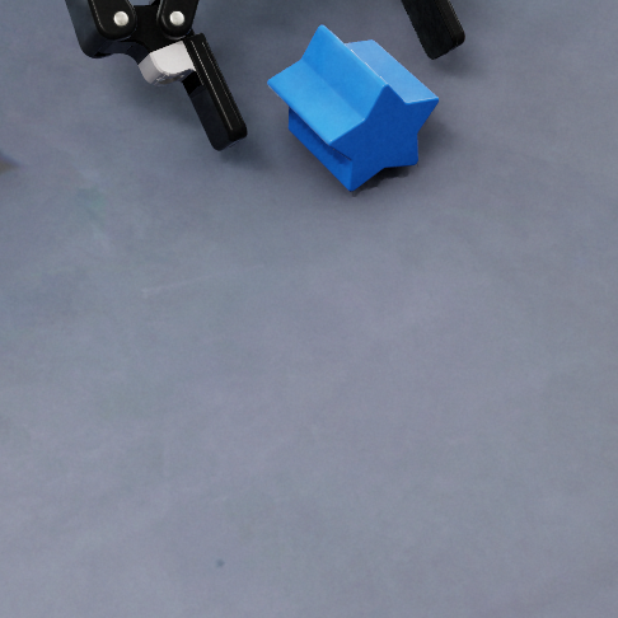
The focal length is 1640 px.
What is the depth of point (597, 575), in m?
0.439
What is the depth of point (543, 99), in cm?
59.0
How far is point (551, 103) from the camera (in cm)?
58.8
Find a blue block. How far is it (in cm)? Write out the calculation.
Position in the image: (337, 92)
Opposite edges: (301, 58), (415, 164)
Size in pixels = sqrt((415 - 301)^2 + (164 - 58)^2) = 156 px
Actual size: about 5.3 cm
Depth = focal length * actual size / size in pixels = 1640 * 5.3 / 156 = 55.7 cm
